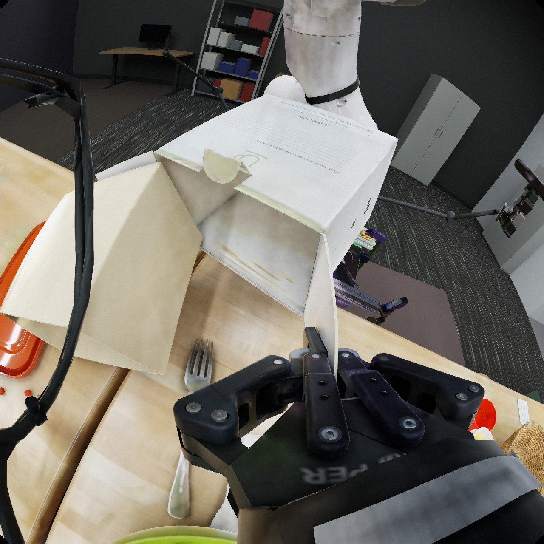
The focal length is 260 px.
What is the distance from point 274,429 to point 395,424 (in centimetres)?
3.8

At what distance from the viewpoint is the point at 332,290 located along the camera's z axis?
12.3 cm

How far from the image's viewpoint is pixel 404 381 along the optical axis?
0.356 feet

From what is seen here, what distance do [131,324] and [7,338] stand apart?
0.217 m

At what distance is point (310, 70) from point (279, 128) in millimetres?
191

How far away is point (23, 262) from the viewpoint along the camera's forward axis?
6.62 inches

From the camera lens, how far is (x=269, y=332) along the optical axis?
1.060 ft

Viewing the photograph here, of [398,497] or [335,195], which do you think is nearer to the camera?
[398,497]

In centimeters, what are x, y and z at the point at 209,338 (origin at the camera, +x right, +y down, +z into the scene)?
(-7.4, 7.8, 29.4)

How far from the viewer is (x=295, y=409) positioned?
8.4 centimetres

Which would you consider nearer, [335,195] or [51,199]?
[335,195]

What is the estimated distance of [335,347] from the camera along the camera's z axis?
114 mm

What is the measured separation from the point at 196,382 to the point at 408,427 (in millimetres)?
226

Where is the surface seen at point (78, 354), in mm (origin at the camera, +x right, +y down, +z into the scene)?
(-206, 88, 215)

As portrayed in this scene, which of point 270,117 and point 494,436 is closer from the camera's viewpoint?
point 270,117

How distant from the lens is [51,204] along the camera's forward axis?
1.073 feet

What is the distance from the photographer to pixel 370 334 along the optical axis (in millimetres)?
370
